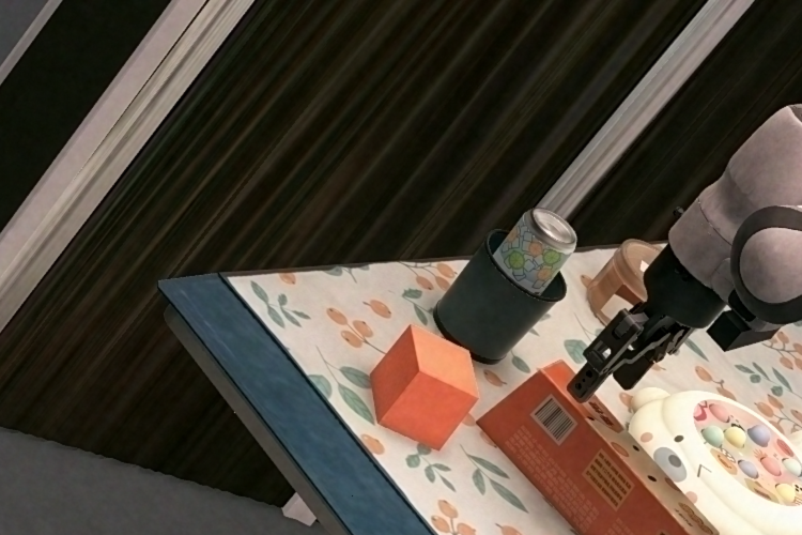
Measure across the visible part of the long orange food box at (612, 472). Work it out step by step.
Real size: about 9.5 cm
Edge pixels: (563, 518), (641, 446)
Apparent size = sqrt((641 - 563)^2 + (518 - 446)^2) = 106 px
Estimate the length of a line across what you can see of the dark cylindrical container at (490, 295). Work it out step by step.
Real size: about 8.3 cm
Edge pixels: (461, 271), (532, 328)
Apparent size = sqrt((532 - 461)^2 + (328 - 271)^2) = 91 px
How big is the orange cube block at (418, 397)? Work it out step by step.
Real size: about 9.6 cm
Edge pixels: (402, 434), (445, 340)
Apparent size = sqrt((445 - 402)^2 + (434 - 340)^2) = 103 px
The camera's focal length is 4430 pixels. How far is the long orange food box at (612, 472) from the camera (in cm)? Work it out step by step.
Distance from the camera = focal length * real size / apparent size = 4430 * 9.5 / 106 = 397.0 cm
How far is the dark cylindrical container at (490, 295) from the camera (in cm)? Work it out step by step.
Distance from the camera = focal length * real size / apparent size = 4430 * 8.3 / 91 = 404.1 cm
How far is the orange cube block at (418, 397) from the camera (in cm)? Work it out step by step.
Distance from the camera = focal length * real size / apparent size = 4430 * 9.6 / 103 = 412.9 cm
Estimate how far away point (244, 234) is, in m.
4.815
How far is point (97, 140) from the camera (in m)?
3.514
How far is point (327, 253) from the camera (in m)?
4.873
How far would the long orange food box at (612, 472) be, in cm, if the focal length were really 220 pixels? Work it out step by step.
Distance from the camera = focal length * real size / apparent size = 220 * 9.5 / 106 = 19.7 cm
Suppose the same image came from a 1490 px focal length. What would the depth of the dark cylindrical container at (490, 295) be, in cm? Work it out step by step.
Distance from the camera = focal length * real size / apparent size = 1490 * 8.3 / 91 = 135.9 cm
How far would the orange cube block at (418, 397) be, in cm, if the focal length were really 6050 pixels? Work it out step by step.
Distance from the camera = focal length * real size / apparent size = 6050 * 9.6 / 103 = 563.9 cm
